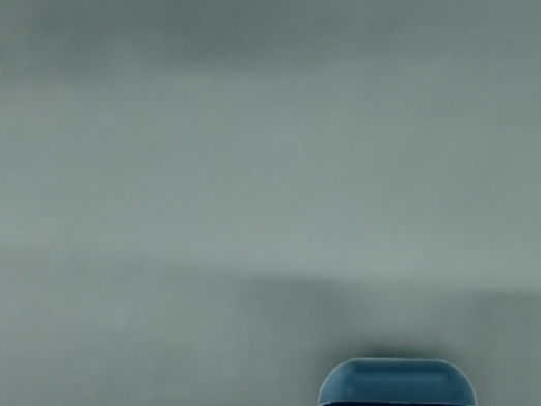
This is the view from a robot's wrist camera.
The camera sees pixel 408,401 at a depth of 117 mm.
A straight line from pixel 408,401 to pixel 393,404 would be 21 mm long.
The distance between the lens and pixel 376,404 is 137 mm.
Pixel 393,404 appears at a camera distance of 136 mm.
